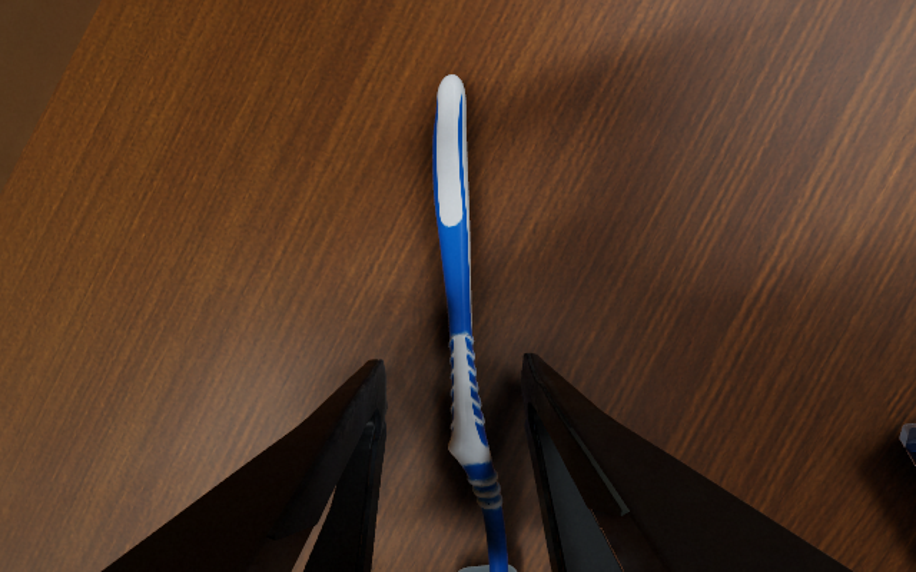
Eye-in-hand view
Along the approach axis only, how far from the fingertips to point 342,369 in metres? Just the number.
0.010
Are my finger tips less than 0.06 m off from point 193,125?
No
Is point 342,369 leftwards compared to the claw?
Yes
Range to point 109,145 in metres? Just the number.
0.125
Would the jaws have to travel up or down in the wrist-cam image to be aimed directly at point 109,145?
up
left/right distance from the fingertips to point 109,145
In metres, please. Just the number. Use signs: + is right.
-0.124
